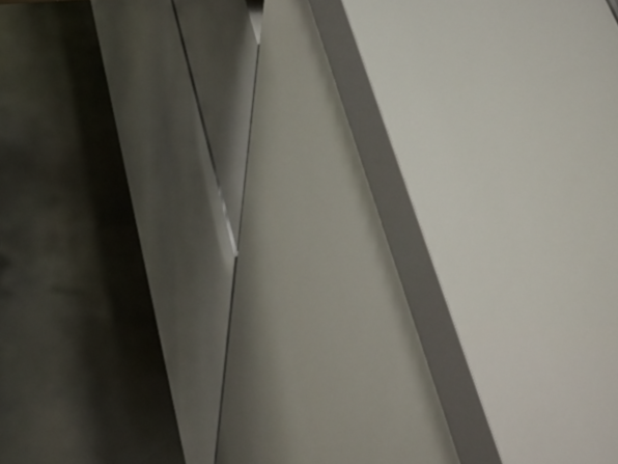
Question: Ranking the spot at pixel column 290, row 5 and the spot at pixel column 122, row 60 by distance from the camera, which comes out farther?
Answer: the spot at pixel column 122, row 60

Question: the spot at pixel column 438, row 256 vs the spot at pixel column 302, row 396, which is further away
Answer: the spot at pixel column 302, row 396

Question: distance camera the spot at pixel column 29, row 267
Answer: 70.5 inches

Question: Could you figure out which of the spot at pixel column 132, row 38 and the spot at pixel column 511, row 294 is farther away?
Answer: the spot at pixel column 132, row 38

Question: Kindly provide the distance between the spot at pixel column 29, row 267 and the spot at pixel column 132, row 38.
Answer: 12.5 inches

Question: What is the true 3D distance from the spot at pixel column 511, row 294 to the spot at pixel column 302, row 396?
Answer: 16.3 inches

